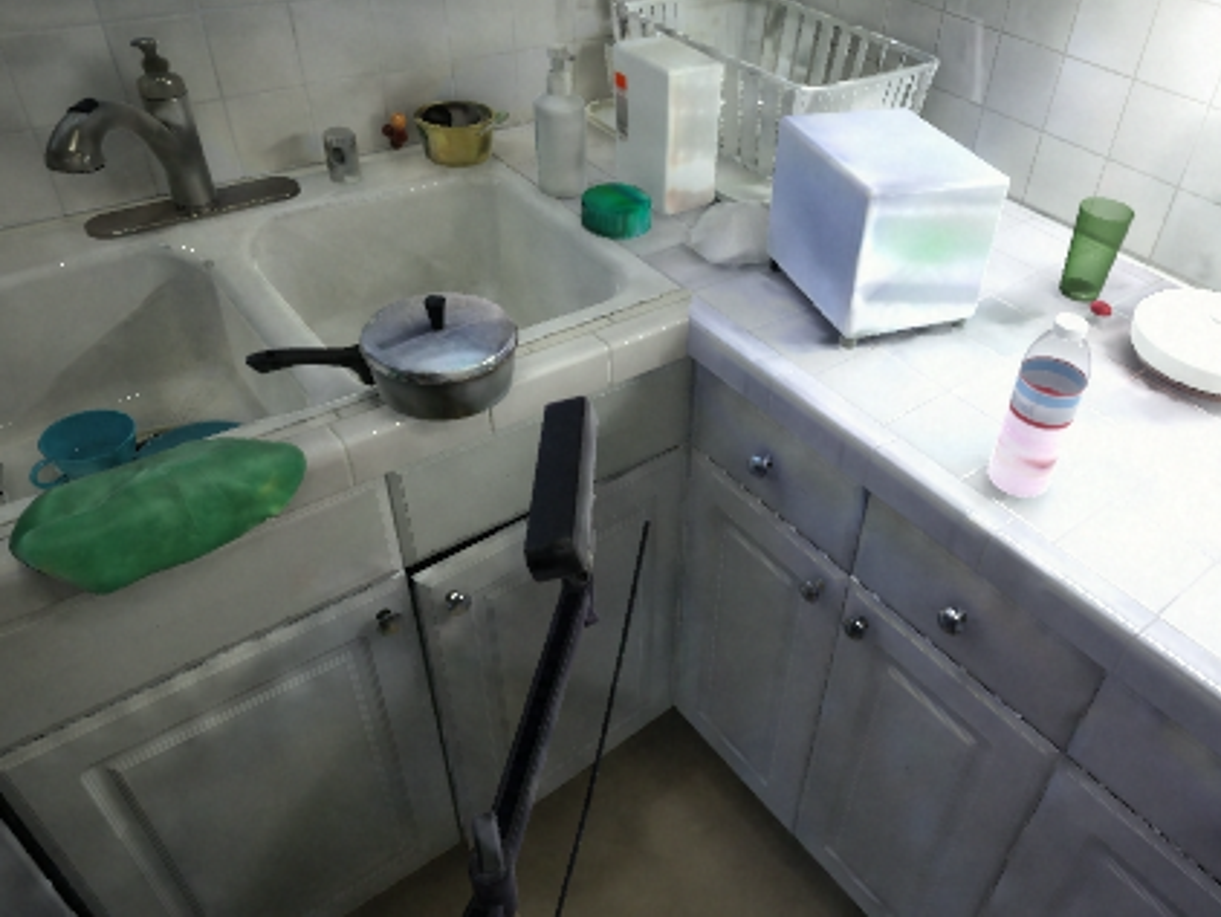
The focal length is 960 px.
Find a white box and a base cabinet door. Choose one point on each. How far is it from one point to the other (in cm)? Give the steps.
White box: at (661, 160), depth ~ 133.4 cm
Base cabinet door: at (883, 805), depth ~ 129.2 cm
Difference in the image plane ~ 93.0 cm
Depth difference = 133.4 - 129.2 = 4.2 cm
Distance = sqrt(difference in the image plane**2 + depth difference**2) = sqrt(93.0**2 + 4.2**2) = 93.1 cm
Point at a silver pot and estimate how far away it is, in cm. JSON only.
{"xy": [429, 403], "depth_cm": 96.6}
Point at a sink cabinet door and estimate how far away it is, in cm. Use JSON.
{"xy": [232, 779], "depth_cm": 110.2}
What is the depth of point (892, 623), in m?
1.125
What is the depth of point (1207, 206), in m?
1.283
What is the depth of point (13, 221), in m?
1.208
